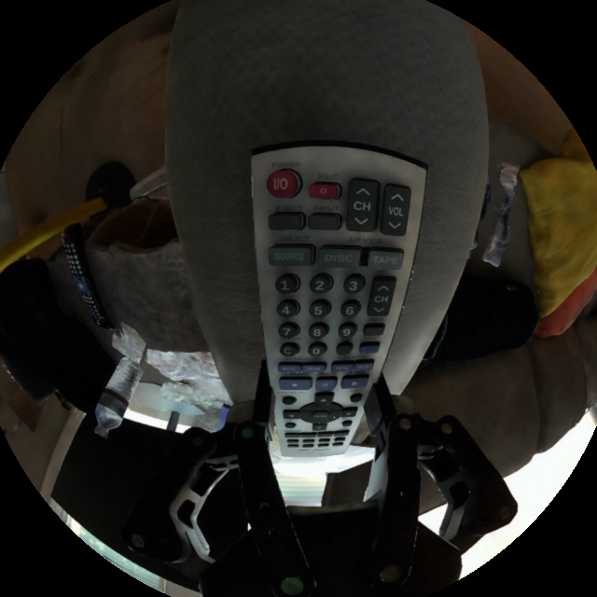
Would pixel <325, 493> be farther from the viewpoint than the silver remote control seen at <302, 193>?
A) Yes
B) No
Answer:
A
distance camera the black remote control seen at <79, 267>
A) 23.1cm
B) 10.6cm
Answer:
A
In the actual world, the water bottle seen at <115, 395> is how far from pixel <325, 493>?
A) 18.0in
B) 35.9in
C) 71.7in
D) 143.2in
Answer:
A
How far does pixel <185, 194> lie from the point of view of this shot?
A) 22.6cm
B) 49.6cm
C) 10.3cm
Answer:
C
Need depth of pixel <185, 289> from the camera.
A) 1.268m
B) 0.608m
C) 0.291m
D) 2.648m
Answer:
C
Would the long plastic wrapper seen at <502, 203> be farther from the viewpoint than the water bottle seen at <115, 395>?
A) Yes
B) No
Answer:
B
